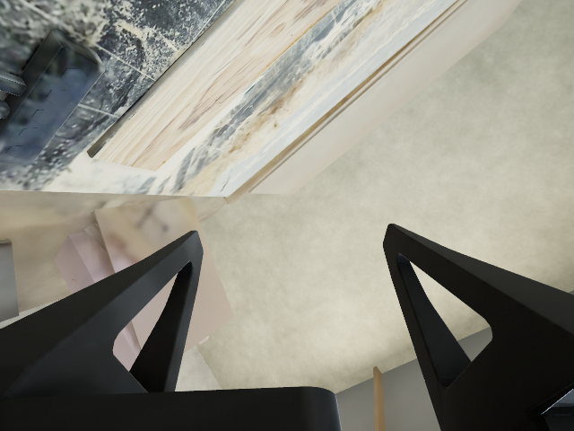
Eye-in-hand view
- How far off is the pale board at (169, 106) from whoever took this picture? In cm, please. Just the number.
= 54.3
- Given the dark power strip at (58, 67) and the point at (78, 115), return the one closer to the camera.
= dark power strip at (58, 67)
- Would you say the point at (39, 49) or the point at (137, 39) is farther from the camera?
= point at (137, 39)
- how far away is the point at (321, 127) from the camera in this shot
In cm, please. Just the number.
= 195.2
